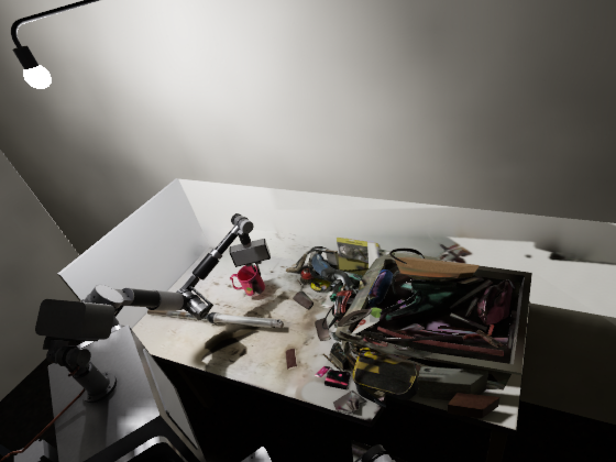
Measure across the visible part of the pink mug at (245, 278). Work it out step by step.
Physical span: about 13.6 cm
Opposite edges: (240, 268), (254, 295)
Span in pixels = sqrt((254 - 240)^2 + (295 - 268)^2) = 30 px
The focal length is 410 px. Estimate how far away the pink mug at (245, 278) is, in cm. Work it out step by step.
Distance = focal length * physical span / span in pixels = 410 * 13.6 / 30 = 185.9 cm
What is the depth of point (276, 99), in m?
1.490
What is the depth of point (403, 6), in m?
1.144
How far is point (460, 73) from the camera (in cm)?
120.4
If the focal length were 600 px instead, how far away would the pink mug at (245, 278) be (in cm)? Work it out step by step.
Distance = focal length * physical span / span in pixels = 600 * 13.6 / 30 = 272.0 cm
